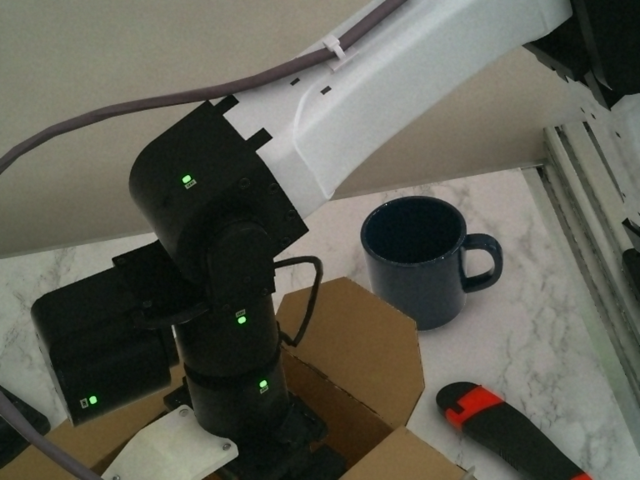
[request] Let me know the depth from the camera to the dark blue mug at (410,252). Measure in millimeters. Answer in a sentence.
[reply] The dark blue mug at (410,252) sits about 959 mm away.
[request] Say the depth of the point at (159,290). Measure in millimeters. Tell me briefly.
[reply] 537 mm or so.
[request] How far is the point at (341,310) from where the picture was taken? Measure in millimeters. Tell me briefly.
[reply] Depth: 685 mm.
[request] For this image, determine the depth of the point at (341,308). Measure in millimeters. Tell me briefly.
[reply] 685 mm, roughly.
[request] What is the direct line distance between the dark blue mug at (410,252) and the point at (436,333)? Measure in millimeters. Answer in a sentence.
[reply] It comes to 85 mm.
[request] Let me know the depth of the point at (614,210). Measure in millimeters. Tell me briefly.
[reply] Approximately 1000 mm.
